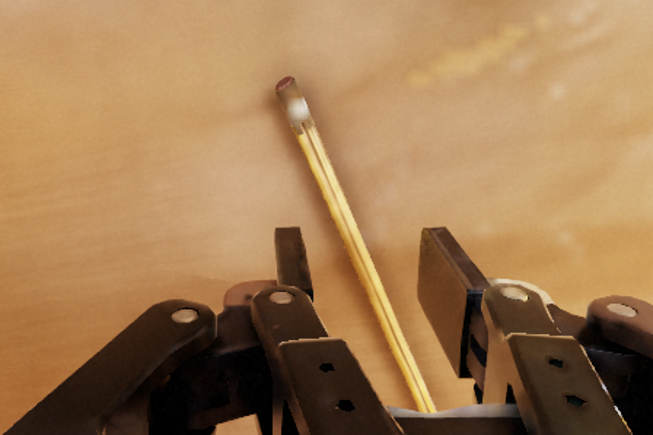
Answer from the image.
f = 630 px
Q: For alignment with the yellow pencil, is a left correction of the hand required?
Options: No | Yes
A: No
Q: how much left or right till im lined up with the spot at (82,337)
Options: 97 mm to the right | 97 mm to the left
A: 97 mm to the left
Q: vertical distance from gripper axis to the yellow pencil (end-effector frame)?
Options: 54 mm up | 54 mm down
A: 54 mm down
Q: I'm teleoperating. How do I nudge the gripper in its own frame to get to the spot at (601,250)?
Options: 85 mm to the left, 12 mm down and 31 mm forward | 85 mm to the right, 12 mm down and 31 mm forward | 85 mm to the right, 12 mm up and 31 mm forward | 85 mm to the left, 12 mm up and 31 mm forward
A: 85 mm to the right, 12 mm down and 31 mm forward
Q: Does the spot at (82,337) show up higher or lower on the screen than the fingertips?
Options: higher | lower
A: lower
